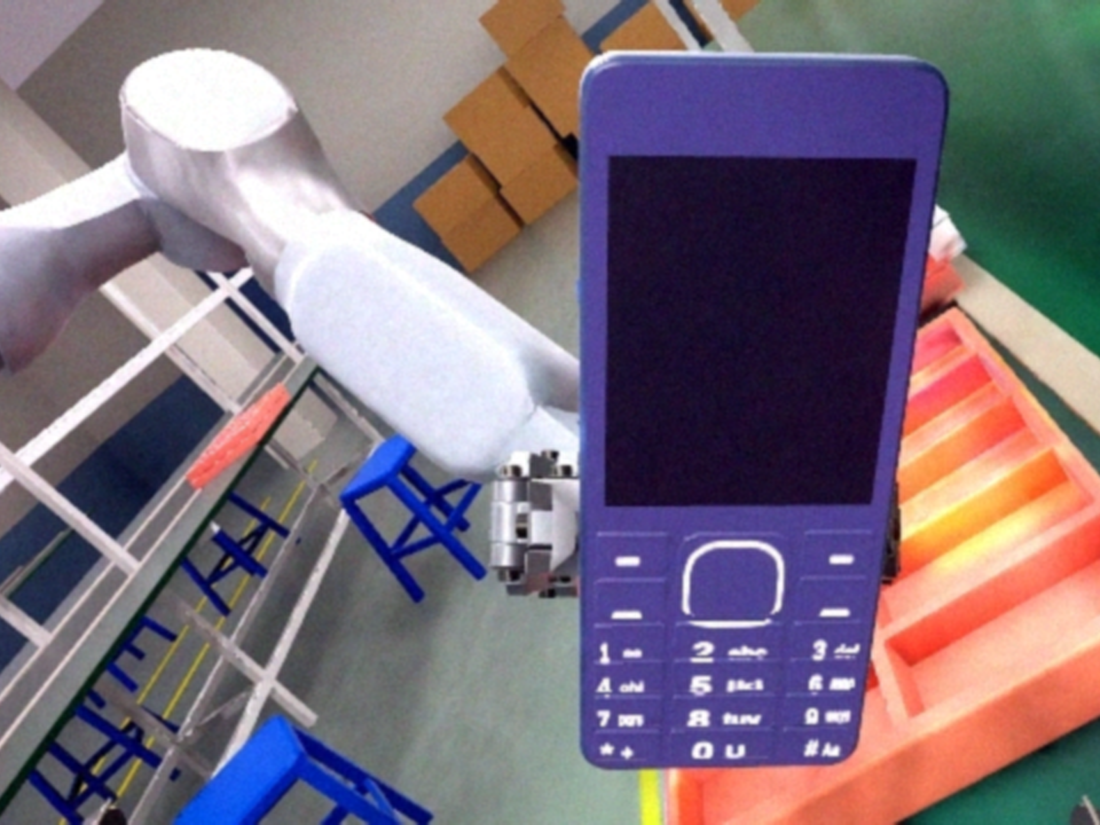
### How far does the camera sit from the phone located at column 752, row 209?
15.4 cm

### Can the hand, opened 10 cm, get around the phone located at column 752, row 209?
Yes

